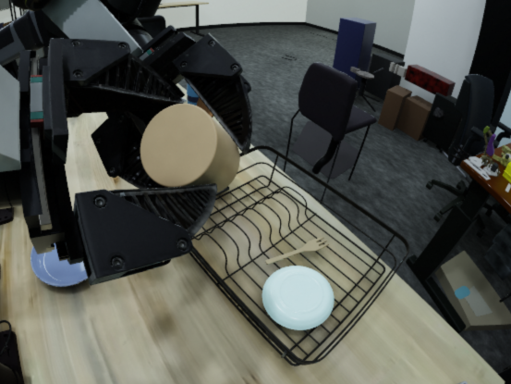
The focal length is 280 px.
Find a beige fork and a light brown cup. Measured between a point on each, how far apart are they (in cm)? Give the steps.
Beige fork: pixel (311, 244), depth: about 50.6 cm
Light brown cup: pixel (192, 140), depth: about 18.1 cm
Difference across the image: about 25.5 cm
Depth difference = 50.6 - 18.1 = 32.5 cm
Total distance = sqrt(difference across the image^2 + depth difference^2) = sqrt(25.5^2 + 32.5^2) = 41.3 cm
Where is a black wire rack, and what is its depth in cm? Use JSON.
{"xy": [338, 193], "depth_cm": 52.4}
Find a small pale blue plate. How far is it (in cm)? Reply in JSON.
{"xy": [298, 297], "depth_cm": 40.6}
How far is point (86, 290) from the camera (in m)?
0.43
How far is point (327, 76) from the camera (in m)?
1.36
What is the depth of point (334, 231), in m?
0.56
